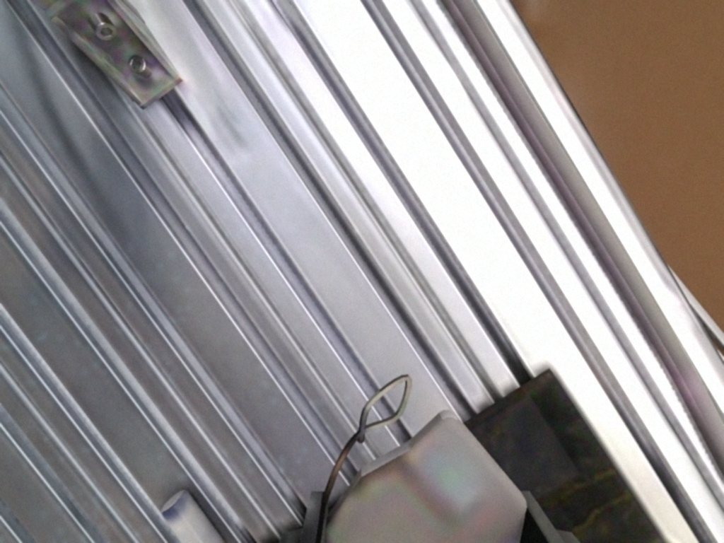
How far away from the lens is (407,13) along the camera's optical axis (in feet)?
0.566

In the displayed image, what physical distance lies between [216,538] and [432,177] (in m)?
0.250

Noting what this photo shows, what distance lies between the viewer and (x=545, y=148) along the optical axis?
0.170 meters

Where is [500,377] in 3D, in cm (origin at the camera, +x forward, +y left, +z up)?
(19.0, -8.2, -6.3)

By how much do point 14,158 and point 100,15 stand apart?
0.325 feet

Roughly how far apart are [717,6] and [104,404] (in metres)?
0.548

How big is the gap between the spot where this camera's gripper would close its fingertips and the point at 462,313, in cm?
10.8

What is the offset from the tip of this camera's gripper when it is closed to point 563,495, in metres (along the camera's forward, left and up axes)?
(0.095, -0.106, -0.062)

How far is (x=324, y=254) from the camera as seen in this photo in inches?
7.30

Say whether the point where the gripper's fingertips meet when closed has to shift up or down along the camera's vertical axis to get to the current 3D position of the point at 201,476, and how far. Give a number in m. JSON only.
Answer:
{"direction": "down", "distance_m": 0.059}

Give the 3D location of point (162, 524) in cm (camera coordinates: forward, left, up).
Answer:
(21.2, 13.3, -16.8)

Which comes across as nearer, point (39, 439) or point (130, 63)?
point (130, 63)

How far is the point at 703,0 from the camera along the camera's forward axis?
10.42 inches

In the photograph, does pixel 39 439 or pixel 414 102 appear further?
pixel 39 439

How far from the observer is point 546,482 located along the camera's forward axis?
195 millimetres

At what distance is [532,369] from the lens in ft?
0.622

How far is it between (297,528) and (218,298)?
0.153 metres

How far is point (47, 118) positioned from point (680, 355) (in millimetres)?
380

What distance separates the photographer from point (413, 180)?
0.593ft

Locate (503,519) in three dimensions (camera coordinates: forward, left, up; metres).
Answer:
(0.090, -0.040, -0.070)

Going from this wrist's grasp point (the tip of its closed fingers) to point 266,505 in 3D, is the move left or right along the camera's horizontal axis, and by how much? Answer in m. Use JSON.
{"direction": "left", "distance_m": 0.078}

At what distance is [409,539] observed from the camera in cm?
9.1

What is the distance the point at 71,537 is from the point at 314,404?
0.182 m

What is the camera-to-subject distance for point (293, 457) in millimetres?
197

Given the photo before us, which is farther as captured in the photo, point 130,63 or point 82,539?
point 82,539
